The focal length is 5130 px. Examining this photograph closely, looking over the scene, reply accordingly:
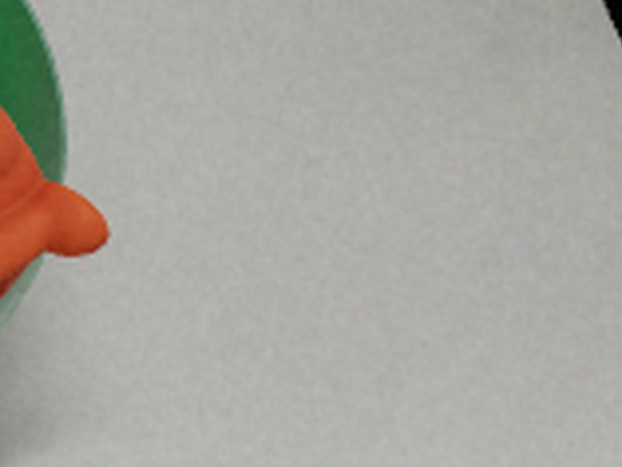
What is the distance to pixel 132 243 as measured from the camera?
1259mm

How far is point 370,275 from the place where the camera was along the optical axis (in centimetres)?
126.4

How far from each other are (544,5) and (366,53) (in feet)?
0.157

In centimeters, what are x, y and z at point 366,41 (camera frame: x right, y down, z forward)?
(1.4, -4.8, 128.6)

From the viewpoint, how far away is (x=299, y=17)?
1286 millimetres

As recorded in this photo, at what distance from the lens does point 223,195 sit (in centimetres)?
126.6

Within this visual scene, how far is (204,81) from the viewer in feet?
4.187

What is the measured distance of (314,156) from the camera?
1.273m

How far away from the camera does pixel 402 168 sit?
4.185 ft

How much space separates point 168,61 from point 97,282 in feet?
0.203

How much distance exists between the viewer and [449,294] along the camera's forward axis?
1.265 m

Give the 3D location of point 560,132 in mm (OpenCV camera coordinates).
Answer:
(62, -25, 1285)

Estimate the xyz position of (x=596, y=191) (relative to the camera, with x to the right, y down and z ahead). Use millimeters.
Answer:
(71, -10, 1280)

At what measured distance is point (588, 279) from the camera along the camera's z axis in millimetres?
1272
